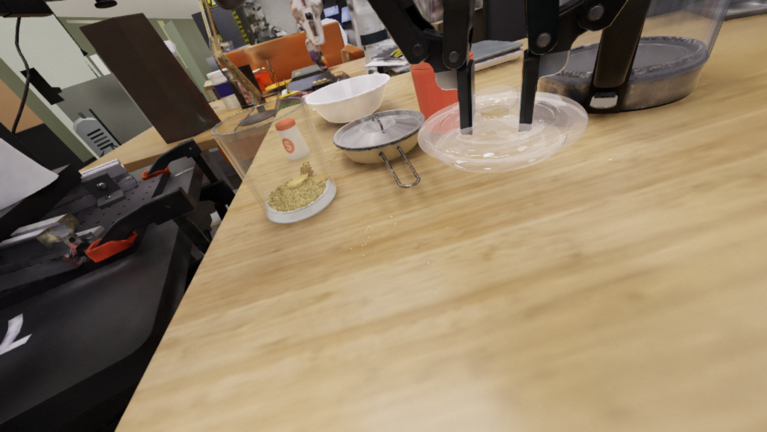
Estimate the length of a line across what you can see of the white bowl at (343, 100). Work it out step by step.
Physical size ≈ 12.4 cm
Opposite edges: (316, 111), (385, 88)
Size in pixels = √((385 − 316)² + (111 − 88)²) = 73 px
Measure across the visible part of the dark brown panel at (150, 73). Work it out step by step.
Physical size ≈ 19.5 cm
Opposite edges: (127, 91), (174, 56)
Size in pixels = √((174 − 127)² + (91 − 56)²) = 59 px
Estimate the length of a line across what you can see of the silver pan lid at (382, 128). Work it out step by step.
Physical size ≈ 11.9 cm
Opposite edges: (332, 141), (425, 118)
Size in pixels = √((425 − 332)² + (141 − 118)²) = 96 px
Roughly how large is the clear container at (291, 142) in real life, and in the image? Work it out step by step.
Physical size ≈ 12.6 cm
Opposite edges: (254, 106), (295, 222)
Size in pixels = √((295 − 254)² + (222 − 106)²) = 123 px
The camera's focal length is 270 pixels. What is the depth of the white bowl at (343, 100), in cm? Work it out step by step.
Distance from the camera = focal length × physical size ÷ size in pixels = 270 × 12.4 ÷ 73 = 45.9 cm
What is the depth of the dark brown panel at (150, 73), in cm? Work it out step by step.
Distance from the camera = focal length × physical size ÷ size in pixels = 270 × 19.5 ÷ 59 = 89.2 cm
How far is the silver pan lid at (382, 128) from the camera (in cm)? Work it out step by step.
Distance from the camera = focal length × physical size ÷ size in pixels = 270 × 11.9 ÷ 96 = 33.5 cm
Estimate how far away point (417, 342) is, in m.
0.152
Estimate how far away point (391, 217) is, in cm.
24.5
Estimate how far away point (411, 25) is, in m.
0.135
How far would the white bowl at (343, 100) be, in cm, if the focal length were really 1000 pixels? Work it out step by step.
Distance from the camera = focal length × physical size ÷ size in pixels = 1000 × 12.4 ÷ 73 = 169.9 cm
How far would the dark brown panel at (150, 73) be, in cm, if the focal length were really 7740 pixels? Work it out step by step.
Distance from the camera = focal length × physical size ÷ size in pixels = 7740 × 19.5 ÷ 59 = 2558.1 cm
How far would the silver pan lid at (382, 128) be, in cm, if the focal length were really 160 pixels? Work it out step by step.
Distance from the camera = focal length × physical size ÷ size in pixels = 160 × 11.9 ÷ 96 = 19.8 cm
